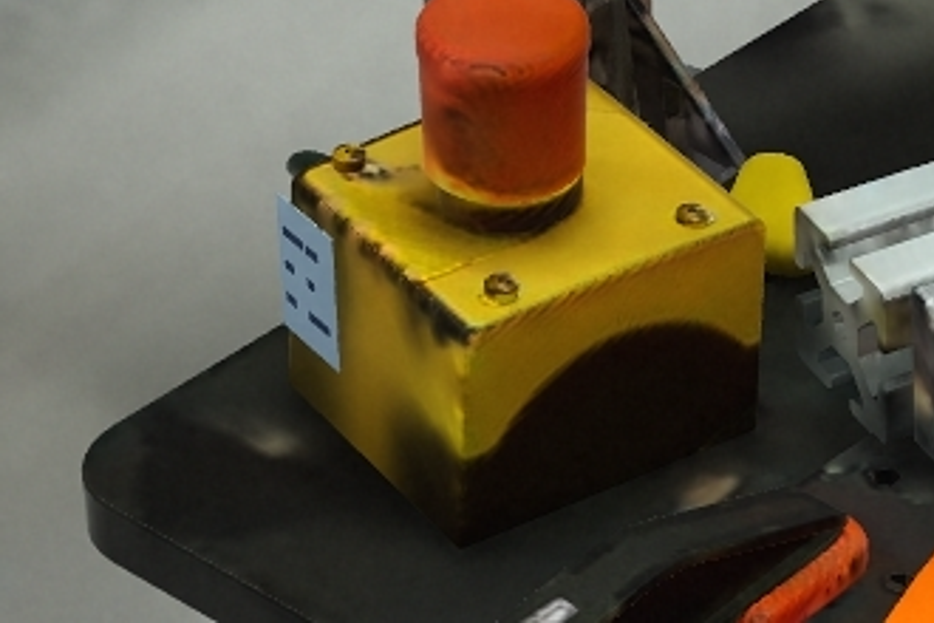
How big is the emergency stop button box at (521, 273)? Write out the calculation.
Real size ~ 9.4 cm
Endpoints: (337, 429), (671, 147)
Size in the image = sqrt((671 - 337)**2 + (429 - 147)**2) = 437 px
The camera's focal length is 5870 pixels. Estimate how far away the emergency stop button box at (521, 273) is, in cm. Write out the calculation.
Distance from the camera = focal length * real size / size in the image = 5870 * 9.4 / 437 = 126.3 cm
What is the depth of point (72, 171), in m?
2.638
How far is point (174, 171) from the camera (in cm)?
263.6
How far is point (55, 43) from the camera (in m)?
2.728
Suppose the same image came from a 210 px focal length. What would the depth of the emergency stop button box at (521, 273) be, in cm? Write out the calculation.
Distance from the camera = focal length * real size / size in the image = 210 * 9.4 / 437 = 4.5 cm
